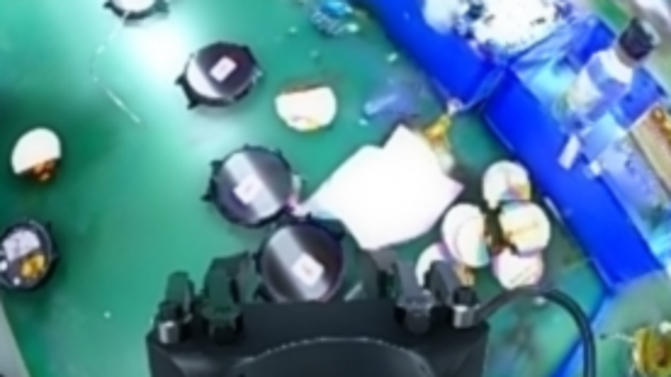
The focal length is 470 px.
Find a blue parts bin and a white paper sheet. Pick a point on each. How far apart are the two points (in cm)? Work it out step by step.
Blue parts bin: pixel (424, 20), depth ≈ 26.4 cm
White paper sheet: pixel (409, 188), depth ≈ 25.2 cm
Difference in the image plane ≈ 10.0 cm
Depth difference = 26.4 − 25.2 = 1.2 cm
Straight-line distance = √(difference in the image plane² + depth difference²) = √(10.0² + 1.2²) = 10.1 cm
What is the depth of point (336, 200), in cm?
24.9
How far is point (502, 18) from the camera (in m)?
0.257
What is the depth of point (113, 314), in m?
0.227
